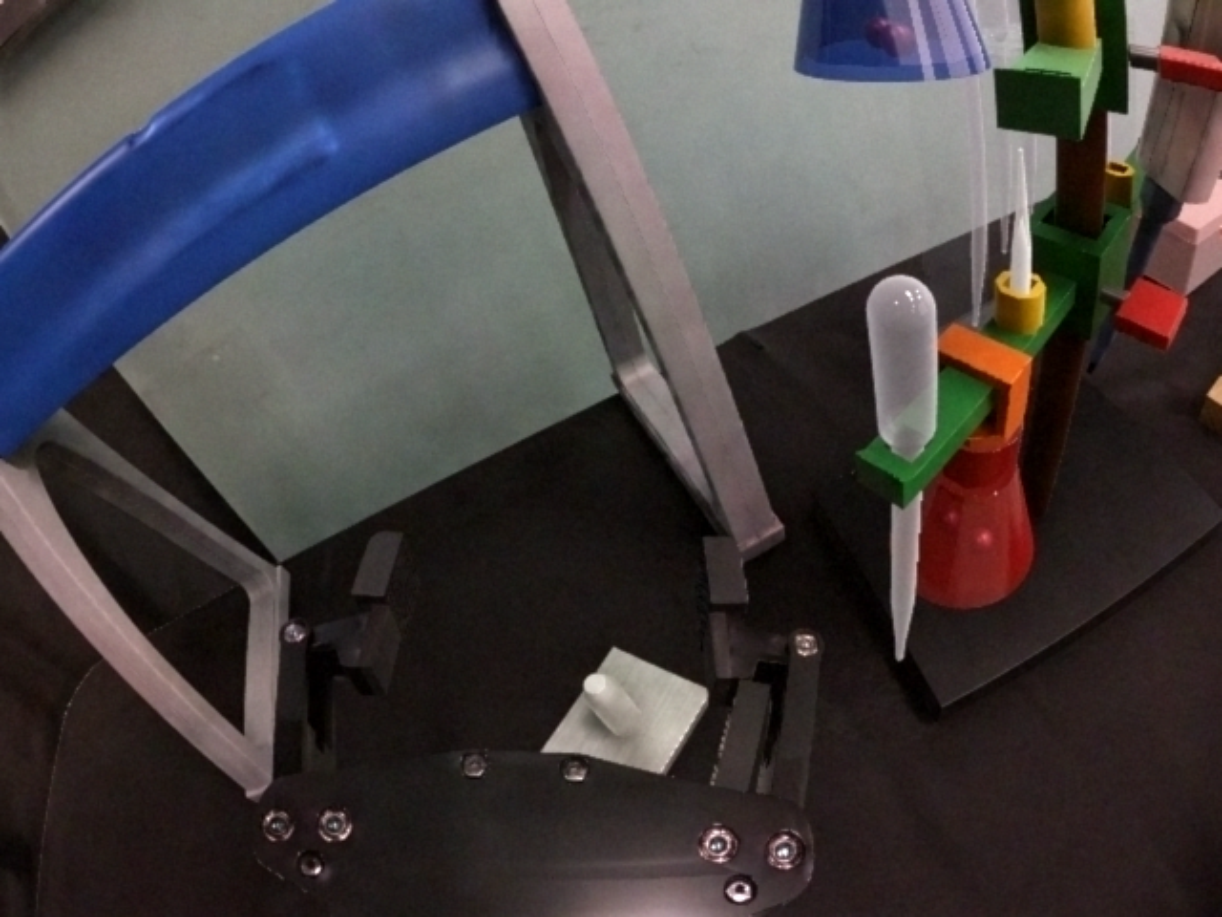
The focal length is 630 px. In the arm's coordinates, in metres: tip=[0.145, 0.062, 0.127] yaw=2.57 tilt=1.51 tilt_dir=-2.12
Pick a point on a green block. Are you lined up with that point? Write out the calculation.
Green block: pixel (1085, 33)
Spot straight below the gripper: (684, 757)
Offset right in the image ~ 0.143 m
Offset up in the image ~ 0.037 m
Image right, in the arm's axes = (cos(yaw), sin(yaw)) = (cos(2.57), sin(2.57)) = (-0.841, 0.541)
Image up, in the arm's axes = (-sin(yaw), cos(yaw)) = (-0.541, -0.841)
Move = offset right * image right + offset up * image up = 0.143 * (-0.841, 0.541) + 0.037 * (-0.541, -0.841) = (-0.140, 0.046) m
Goal = tip + move = (0.145, 0.062) + (-0.140, 0.046) = (0.005, 0.108) m
Distance to move = sqrt((-0.140)**2 + 0.046**2) = 0.147 m
Lined up (within 0.02 m)? 0.147 >= 0.02, so no
